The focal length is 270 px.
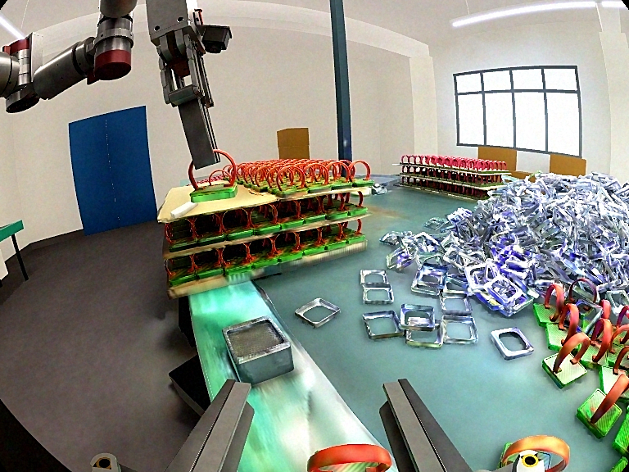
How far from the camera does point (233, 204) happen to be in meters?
0.40

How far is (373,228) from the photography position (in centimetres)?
65.1

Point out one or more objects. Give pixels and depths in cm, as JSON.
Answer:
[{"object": "grey square block", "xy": [262, 337], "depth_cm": 24.1}, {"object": "green square block", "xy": [210, 192], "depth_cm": 23.8}]

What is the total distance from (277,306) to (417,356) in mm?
192

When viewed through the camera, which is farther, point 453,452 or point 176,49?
point 176,49

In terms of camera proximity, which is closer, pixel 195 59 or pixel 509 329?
pixel 195 59

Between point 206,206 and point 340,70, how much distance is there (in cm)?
87.8

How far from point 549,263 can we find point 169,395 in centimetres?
137.1

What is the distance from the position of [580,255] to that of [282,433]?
0.45 m

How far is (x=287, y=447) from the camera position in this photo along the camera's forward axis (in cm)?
15.3

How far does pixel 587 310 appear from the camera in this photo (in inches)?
8.53

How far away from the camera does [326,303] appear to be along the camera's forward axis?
0.34 metres

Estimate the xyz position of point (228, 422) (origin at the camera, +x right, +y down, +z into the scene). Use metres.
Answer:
(-0.032, 0.070, 0.080)

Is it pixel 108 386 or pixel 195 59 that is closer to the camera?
pixel 195 59

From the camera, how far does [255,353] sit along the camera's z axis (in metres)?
0.21

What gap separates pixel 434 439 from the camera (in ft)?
0.22

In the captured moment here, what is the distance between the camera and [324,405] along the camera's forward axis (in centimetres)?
19.1

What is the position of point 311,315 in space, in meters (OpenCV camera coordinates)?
(-0.004, 0.099, 0.325)
